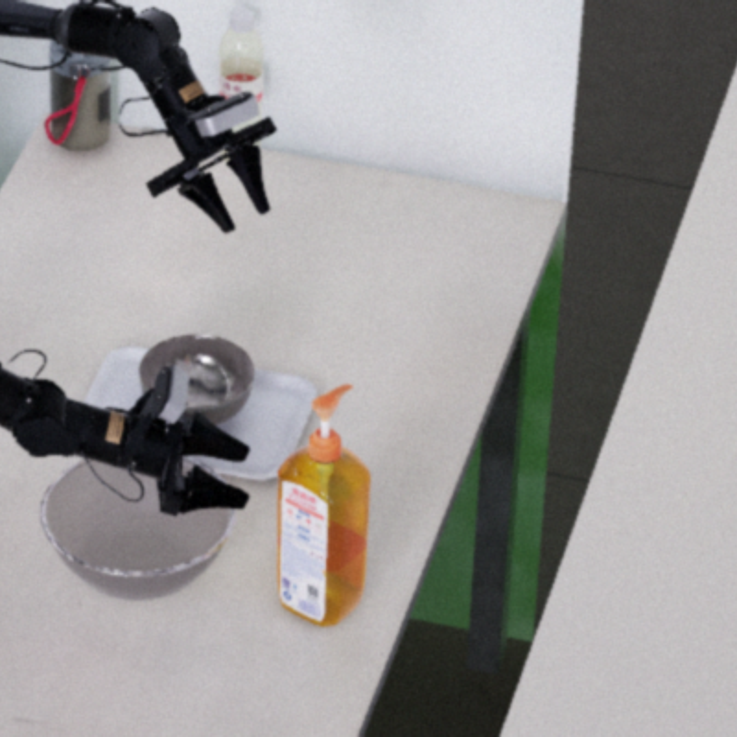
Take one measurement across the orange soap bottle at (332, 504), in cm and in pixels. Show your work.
True size ~ 10.2 cm
Edges: (276, 504), (369, 504)
Size in pixels = 369 - 276 = 93 px
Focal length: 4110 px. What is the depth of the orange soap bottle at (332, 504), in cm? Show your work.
Depth = focal length * true size / size in pixels = 4110 * 10.2 / 93 = 450.8 cm
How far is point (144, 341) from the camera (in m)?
4.962
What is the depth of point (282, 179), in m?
5.223
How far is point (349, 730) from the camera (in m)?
4.442
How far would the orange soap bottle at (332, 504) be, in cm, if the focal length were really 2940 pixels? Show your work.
Depth = focal length * true size / size in pixels = 2940 * 10.2 / 93 = 322.5 cm
